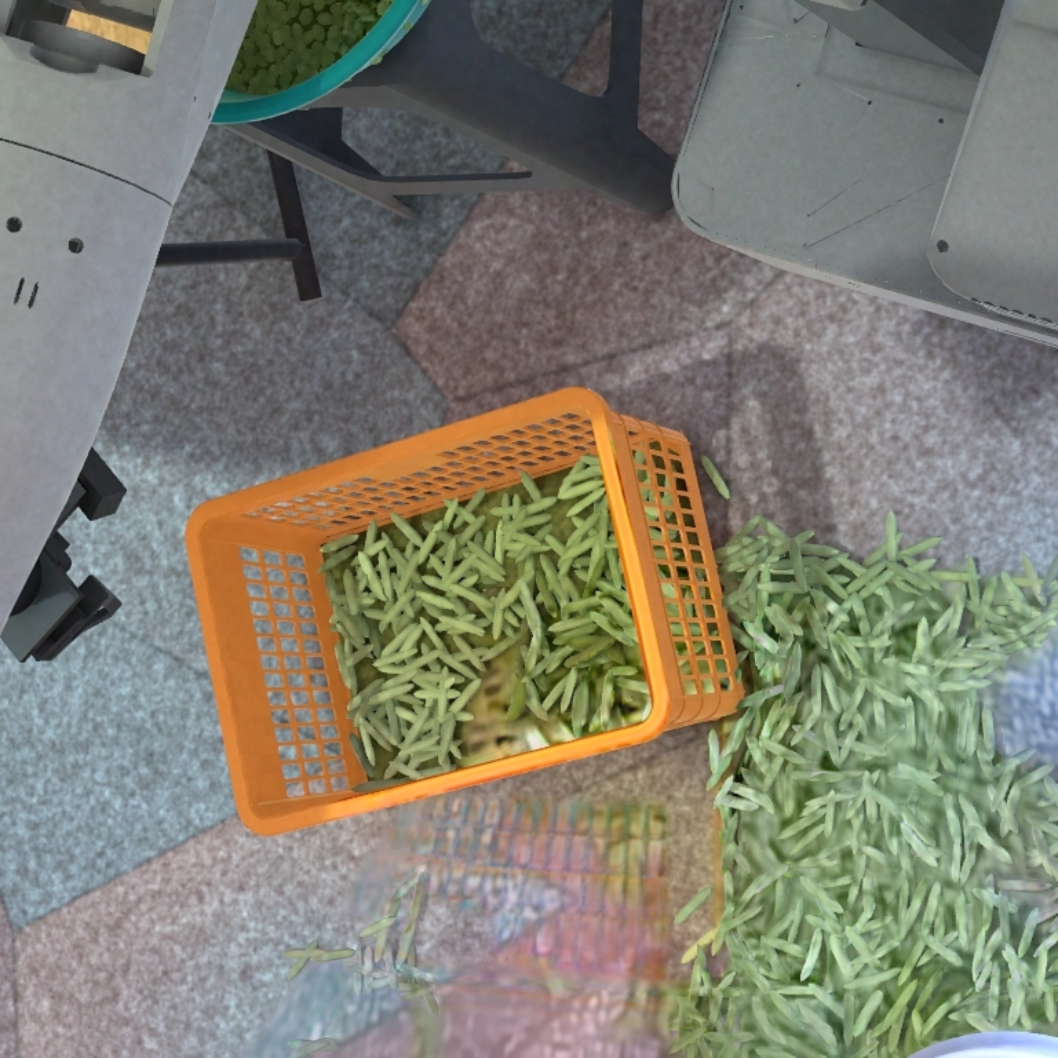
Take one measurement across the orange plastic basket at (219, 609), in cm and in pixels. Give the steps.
Physical size ≈ 31.7 cm
Edge pixels: (415, 435), (501, 778)
Size in the image = √((501 - 415)² + (778 - 435)²) = 354 px
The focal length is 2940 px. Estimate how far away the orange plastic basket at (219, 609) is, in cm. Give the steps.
Distance = focal length × physical size / size in the image = 2940 × 31.7 / 354 = 263.3 cm
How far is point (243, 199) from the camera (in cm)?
297.8
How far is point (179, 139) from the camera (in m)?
1.409
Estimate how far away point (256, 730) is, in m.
2.740
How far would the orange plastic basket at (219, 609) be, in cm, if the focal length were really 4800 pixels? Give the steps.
Distance = focal length × physical size / size in the image = 4800 × 31.7 / 354 = 429.8 cm
